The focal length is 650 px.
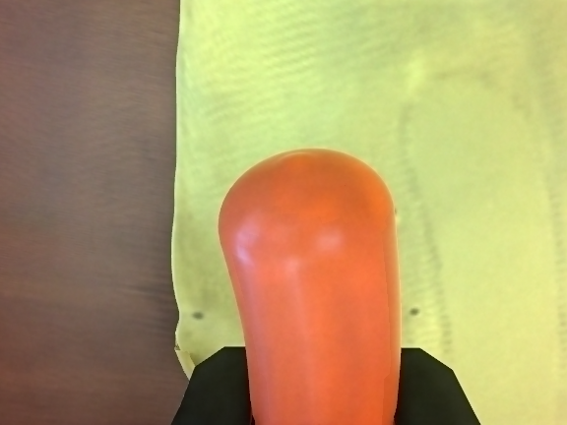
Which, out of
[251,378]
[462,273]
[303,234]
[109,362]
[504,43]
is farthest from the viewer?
[109,362]

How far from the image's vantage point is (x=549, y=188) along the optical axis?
0.152m

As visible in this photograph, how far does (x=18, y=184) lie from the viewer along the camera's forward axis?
0.524ft

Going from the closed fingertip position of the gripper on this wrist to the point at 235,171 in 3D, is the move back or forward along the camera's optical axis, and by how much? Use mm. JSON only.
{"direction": "forward", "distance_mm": 25}

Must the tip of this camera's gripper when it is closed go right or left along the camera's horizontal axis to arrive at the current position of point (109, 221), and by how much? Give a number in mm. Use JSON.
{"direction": "left", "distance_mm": 51}

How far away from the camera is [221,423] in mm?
106

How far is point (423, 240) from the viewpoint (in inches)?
6.33

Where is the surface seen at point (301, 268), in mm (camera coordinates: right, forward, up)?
(2, 83, -7)

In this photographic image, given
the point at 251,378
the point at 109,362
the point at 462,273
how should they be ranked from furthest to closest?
1. the point at 109,362
2. the point at 462,273
3. the point at 251,378

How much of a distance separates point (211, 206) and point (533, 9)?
0.083m

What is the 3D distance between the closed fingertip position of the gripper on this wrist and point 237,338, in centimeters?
5.1

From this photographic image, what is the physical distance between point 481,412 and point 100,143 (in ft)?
0.426

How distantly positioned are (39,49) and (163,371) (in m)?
0.094

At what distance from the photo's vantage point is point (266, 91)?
143mm

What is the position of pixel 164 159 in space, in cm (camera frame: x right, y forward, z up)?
(-2.8, 15.5, 1.2)

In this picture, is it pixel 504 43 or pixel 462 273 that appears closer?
pixel 504 43

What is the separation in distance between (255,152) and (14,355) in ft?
0.309

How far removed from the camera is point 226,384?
4.50 inches

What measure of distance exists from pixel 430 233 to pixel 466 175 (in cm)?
1.7

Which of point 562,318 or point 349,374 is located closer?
point 349,374

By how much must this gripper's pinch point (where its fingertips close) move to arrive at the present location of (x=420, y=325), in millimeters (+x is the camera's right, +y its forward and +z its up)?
(29, 46, 4)

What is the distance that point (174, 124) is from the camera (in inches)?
5.93

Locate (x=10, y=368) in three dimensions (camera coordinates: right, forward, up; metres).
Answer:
(-0.077, 0.189, -0.044)

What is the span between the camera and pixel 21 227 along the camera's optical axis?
166 millimetres

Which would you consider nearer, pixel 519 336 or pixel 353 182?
pixel 353 182

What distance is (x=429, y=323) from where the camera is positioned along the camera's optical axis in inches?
6.84

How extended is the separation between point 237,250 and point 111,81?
7.6cm
